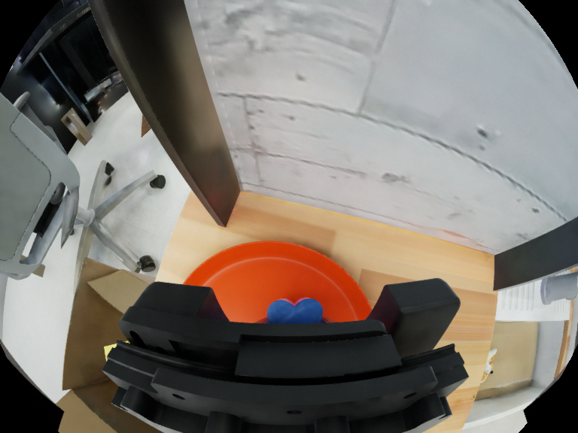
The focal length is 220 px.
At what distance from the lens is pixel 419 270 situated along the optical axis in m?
0.189

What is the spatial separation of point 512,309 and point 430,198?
0.235m

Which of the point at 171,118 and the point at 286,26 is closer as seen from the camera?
the point at 286,26

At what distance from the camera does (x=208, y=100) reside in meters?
0.115

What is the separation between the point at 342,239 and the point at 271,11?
0.614 ft

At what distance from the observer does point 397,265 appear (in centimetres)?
19.2

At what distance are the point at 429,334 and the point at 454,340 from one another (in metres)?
0.207

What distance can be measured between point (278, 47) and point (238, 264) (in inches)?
6.73

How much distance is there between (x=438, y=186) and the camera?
13.3 cm

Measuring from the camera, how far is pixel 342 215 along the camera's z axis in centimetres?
21.2

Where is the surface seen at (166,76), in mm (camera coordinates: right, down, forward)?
(-56, -65, 74)

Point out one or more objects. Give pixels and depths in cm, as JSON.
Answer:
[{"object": "office chair", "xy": [53, 212], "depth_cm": 42.5}]

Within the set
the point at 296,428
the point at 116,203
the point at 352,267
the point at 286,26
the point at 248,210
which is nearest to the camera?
the point at 296,428

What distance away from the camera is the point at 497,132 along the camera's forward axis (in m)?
0.073

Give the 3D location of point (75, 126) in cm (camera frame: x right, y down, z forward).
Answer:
(-150.8, -63.6, 90.9)

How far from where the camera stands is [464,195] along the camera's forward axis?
0.422 ft

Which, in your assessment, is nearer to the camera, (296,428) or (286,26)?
(296,428)

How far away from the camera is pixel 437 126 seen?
91 mm
